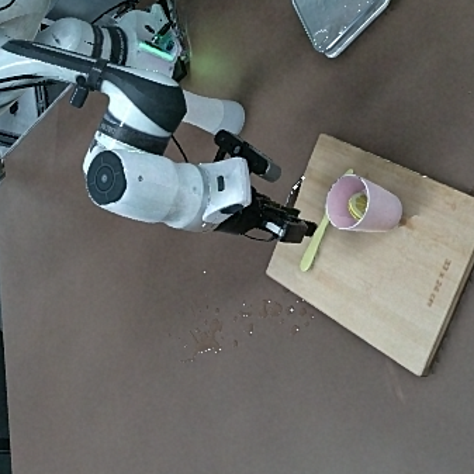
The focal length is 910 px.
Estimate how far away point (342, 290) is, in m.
1.306
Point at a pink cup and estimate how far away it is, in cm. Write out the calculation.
Pixel: (388, 207)
Endpoints: (326, 200), (402, 206)
Size in the image = √((402 - 326)² + (206 - 200)²) = 76 px
True size ≈ 10.3 cm
Depth = focal length · true size / size in the image = 910 · 10.3 / 76 = 123.3 cm
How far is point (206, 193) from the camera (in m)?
1.176
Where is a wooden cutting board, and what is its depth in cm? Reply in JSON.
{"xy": [401, 308], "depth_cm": 121.8}
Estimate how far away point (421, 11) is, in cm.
132.7
